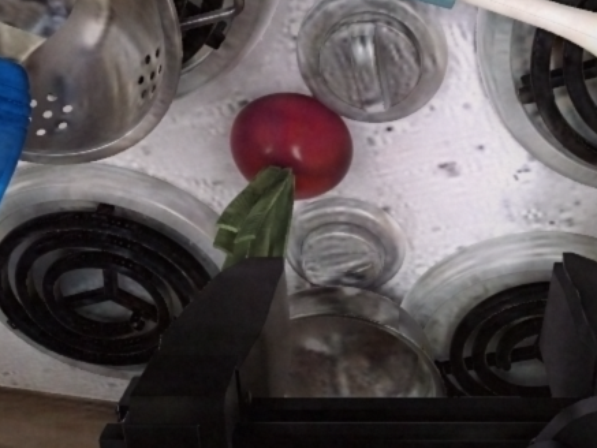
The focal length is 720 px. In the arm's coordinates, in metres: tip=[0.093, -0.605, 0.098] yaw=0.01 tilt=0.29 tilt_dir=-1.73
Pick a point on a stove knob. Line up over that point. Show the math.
Stove knob: pixel (375, 51)
Going straight down, the gripper lands at: (428, 43)
Offset right in the picture ≈ -0.018 m
Offset up in the picture ≈ 0.004 m
Picture right, in the arm's axes = (cos(yaw), sin(yaw)) = (cos(0.01), sin(0.01)) = (1.000, 0.010)
Picture up, in the arm's axes = (-sin(yaw), cos(yaw)) = (-0.010, 1.000)
Move = offset right × picture right + offset up × picture up = -0.018 × (1.000, 0.010) + 0.004 × (-0.010, 1.000) = (-0.018, 0.004) m
Goal = tip + move = (0.093, -0.605) + (-0.018, 0.004) = (0.075, -0.601) m
Length of the move = √((-0.018)² + 0.004²) = 0.018 m
Lined up to begin with (within 0.02 m)? 0.018 < 0.02, so yes
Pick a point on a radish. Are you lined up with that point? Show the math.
Radish: pixel (291, 142)
Going straight down, the gripper lands at: (428, 43)
Offset right in the picture ≈ -0.049 m
Offset up in the picture ≈ -0.035 m
Picture right, in the arm's axes = (cos(yaw), sin(yaw)) = (cos(0.01), sin(0.01)) = (1.000, 0.010)
Picture up, in the arm's axes = (-sin(yaw), cos(yaw)) = (-0.010, 1.000)
Move = offset right × picture right + offset up × picture up = -0.049 × (1.000, 0.010) + (-0.035) × (-0.010, 1.000) = (-0.049, -0.035) m
Goal = tip + move = (0.093, -0.605) + (-0.049, -0.035) = (0.044, -0.640) m
Length of the move = √((-0.049)² + (-0.035)²) = 0.060 m
Lined up (within 0.02 m)? 0.060 ≥ 0.02, so no
